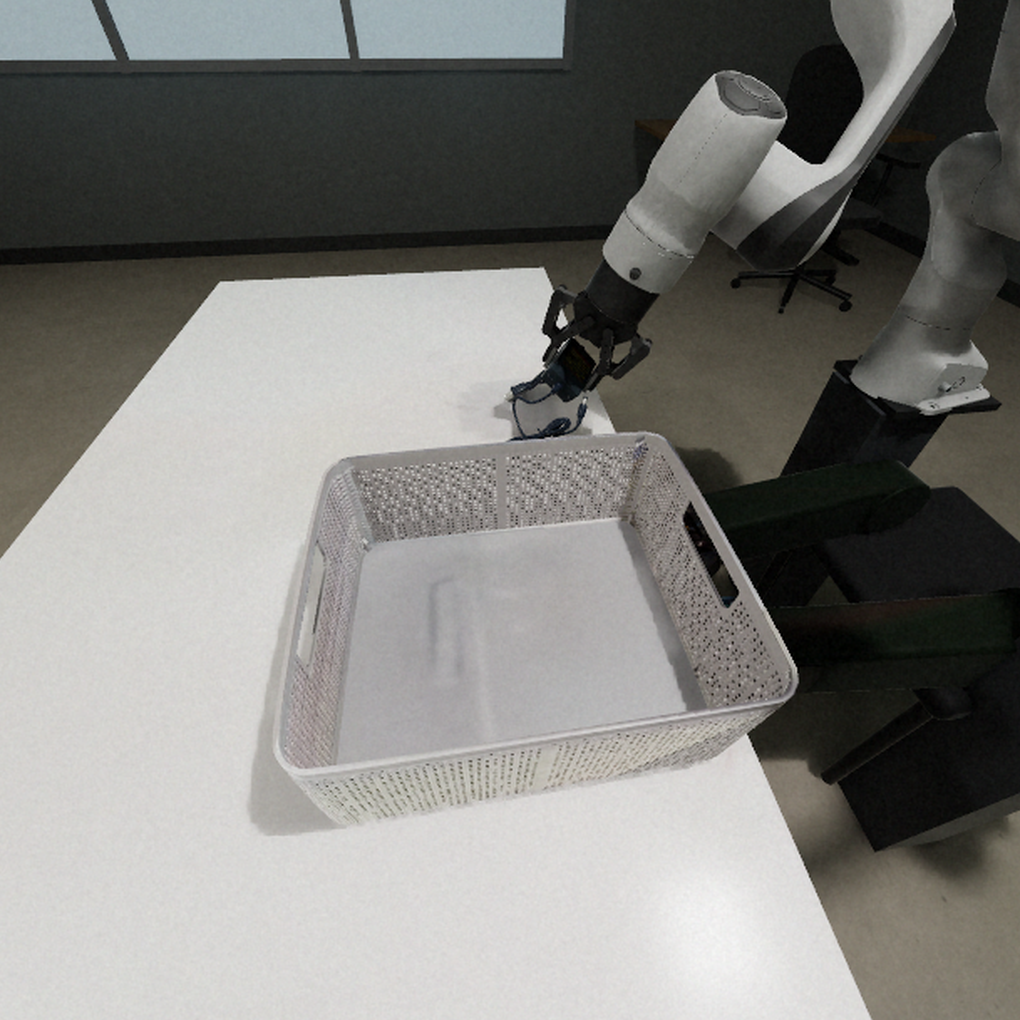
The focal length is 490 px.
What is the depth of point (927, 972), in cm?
84.5
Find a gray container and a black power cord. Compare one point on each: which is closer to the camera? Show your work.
Gray container: at (453, 692), depth ≈ 44.8 cm
Black power cord: at (573, 365), depth ≈ 64.3 cm
Compare the depths: 44.8 < 64.3
Closer: gray container
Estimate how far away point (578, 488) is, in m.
0.564
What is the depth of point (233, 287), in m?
1.117
